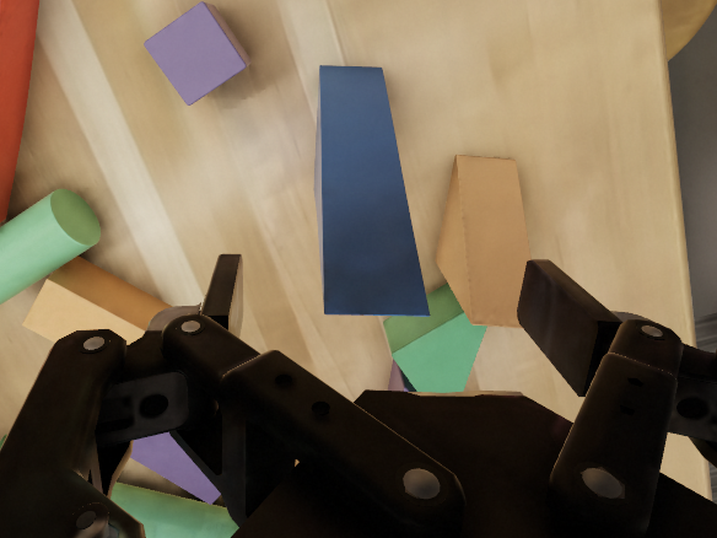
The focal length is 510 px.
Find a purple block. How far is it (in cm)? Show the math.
Position in the image: (200, 57)
Edge pixels: (175, 19), (221, 84)
Size in pixels = sqrt((221 - 175)^2 + (84 - 19)^2) = 80 px
True size: about 3.7 cm
Depth = focal length * true size / size in pixels = 510 * 3.7 / 80 = 23.6 cm
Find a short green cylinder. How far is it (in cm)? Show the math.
Position in the image: (0, 279)
Edge pixels: (8, 221), (45, 276)
Size in pixels = sqrt((45 - 8)^2 + (276 - 221)^2) = 66 px
True size: about 3.8 cm
Depth = focal length * true size / size in pixels = 510 * 3.8 / 66 = 29.4 cm
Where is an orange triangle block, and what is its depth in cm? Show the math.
Position in the image: (475, 214)
Edge pixels: (439, 237), (529, 245)
Size in pixels = sqrt((529 - 439)^2 + (245 - 237)^2) = 90 px
True size: about 5.4 cm
Depth = focal length * true size / size in pixels = 510 * 5.4 / 90 = 30.6 cm
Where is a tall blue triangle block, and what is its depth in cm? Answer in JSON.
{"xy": [367, 160], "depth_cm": 23.3}
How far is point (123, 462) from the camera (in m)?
0.104
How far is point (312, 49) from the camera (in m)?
0.292
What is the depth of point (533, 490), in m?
0.075
